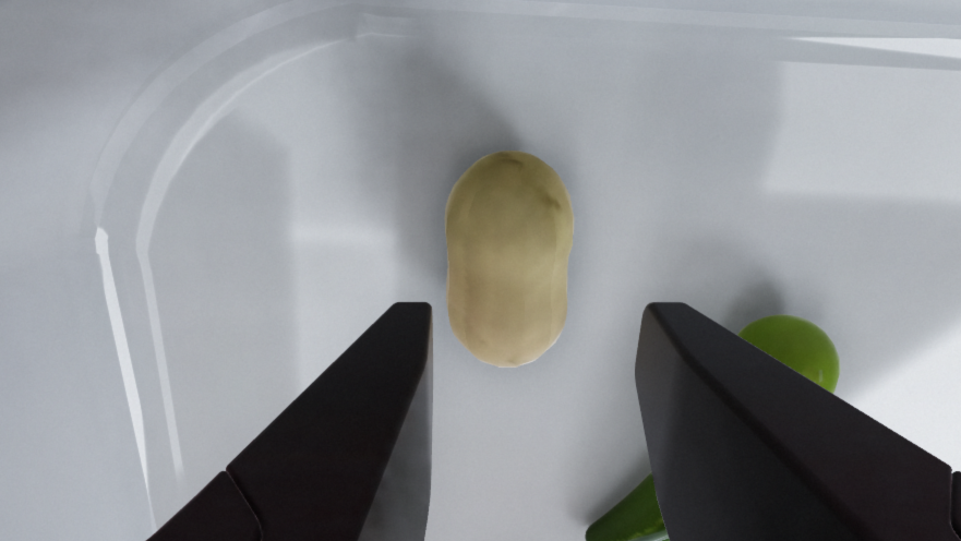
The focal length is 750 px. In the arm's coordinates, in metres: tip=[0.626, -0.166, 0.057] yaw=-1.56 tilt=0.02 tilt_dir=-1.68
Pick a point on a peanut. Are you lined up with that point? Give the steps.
Peanut: pixel (505, 204)
Going straight down, the gripper lands at: (525, 296)
Offset right in the image ~ -0.002 m
Offset up in the image ~ 0.011 m
Image right, in the arm's axes = (cos(yaw), sin(yaw)) = (cos(-1.56), sin(-1.56)) = (0.011, -1.000)
Image up, in the arm's axes = (-sin(yaw), cos(yaw)) = (1.000, 0.011)
Move = offset right * image right + offset up * image up = -0.002 * (0.011, -1.000) + 0.011 * (1.000, 0.011) = (0.011, 0.002) m
New position = tip + move = (0.626, -0.166) + (0.011, 0.002) = (0.637, -0.164) m
Distance to move = sqrt(0.011**2 + 0.002**2) = 0.011 m
Lined up (within 0.02 m)? 0.011 < 0.02, so yes
